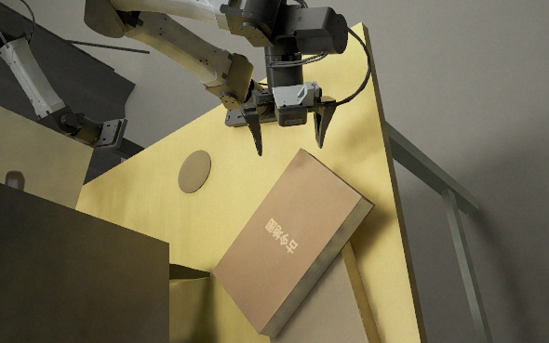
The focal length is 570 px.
Prompt: I'd like the distance from the camera to the brown book near x=279, y=283.
Response: 0.88 m

Prompt: How far away from the viewer does the coaster near x=196, y=169 sit?
Response: 1.25 m

Prompt: Distance to the spot at pixel x=466, y=232 exceeds distance to the spot at pixel x=60, y=228 by how much?
Response: 0.74 m

Prompt: How far off is the spot at pixel x=487, y=116 from whoever took this picture?
Response: 1.69 m

Prompt: How far does the spot at pixel x=383, y=59 lie from the point of view of this shot?
Response: 2.04 m

Prompt: The spot at pixel x=144, y=230 — depth?
Response: 1.30 m

Prompt: Of the spot at pixel x=525, y=54 and the spot at pixel x=360, y=28, which one is farther from the camera?
Response: the spot at pixel x=525, y=54

